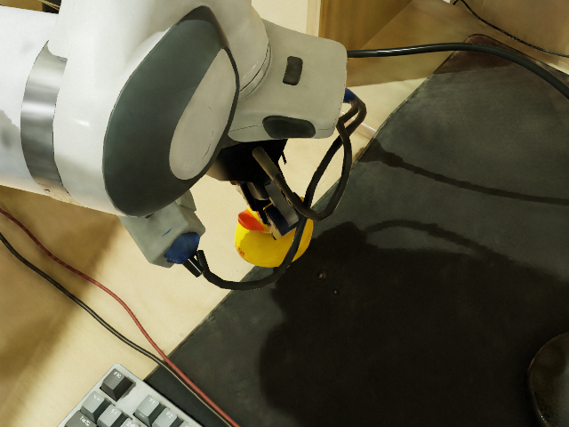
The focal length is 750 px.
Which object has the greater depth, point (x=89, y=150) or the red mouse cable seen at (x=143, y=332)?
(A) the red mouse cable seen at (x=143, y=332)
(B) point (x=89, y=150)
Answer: (A)
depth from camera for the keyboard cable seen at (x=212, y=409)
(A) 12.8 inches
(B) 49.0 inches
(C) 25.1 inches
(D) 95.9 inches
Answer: (C)
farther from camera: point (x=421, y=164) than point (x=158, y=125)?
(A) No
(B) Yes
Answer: (B)
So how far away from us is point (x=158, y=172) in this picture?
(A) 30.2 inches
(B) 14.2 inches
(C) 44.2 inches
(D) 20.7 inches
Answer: (B)
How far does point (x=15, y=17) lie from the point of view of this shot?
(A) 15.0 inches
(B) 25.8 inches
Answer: (A)
